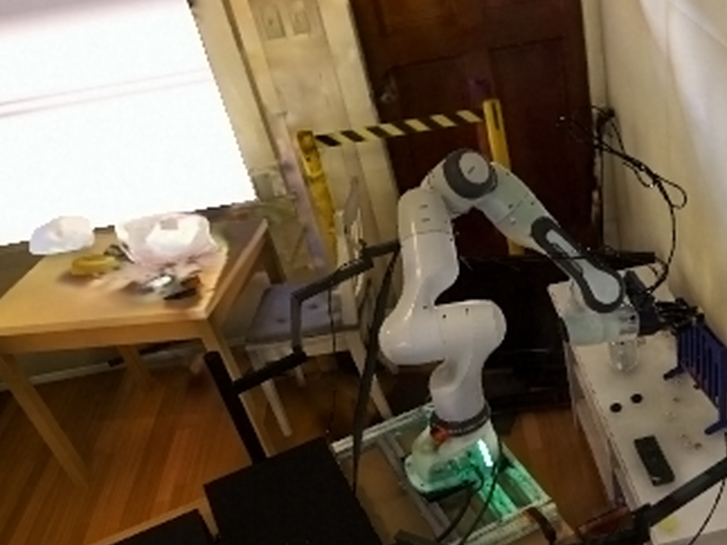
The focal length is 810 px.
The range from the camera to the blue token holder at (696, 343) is 1.9 m.
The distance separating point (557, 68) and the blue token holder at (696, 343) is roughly 1.8 m.
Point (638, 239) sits 3.2 m from the camera.
